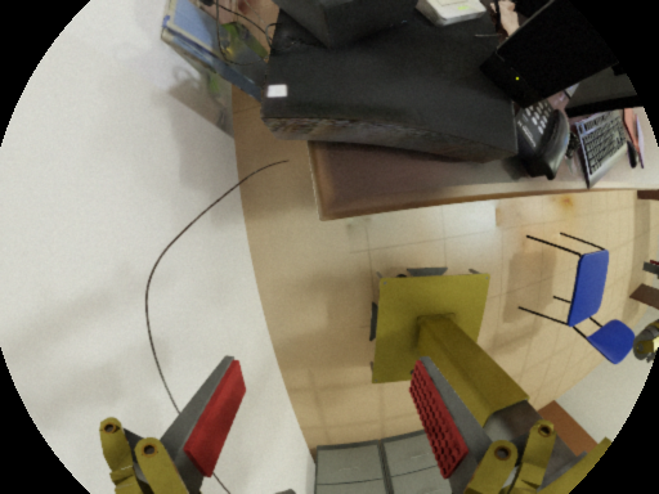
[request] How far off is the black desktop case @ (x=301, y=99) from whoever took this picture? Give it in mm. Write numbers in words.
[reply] two hundred thirty-two millimetres
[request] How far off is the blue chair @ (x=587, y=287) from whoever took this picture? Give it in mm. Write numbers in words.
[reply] six hundred ninety-two millimetres
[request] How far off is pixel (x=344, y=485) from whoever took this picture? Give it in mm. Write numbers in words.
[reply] nine hundred fifty-five millimetres
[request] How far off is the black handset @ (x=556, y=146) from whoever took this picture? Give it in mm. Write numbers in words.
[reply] two hundred fifty-four millimetres
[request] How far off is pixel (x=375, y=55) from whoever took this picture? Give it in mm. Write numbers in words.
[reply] two hundred twenty-two millimetres
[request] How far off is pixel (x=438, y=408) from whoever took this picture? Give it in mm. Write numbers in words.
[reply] seventy millimetres
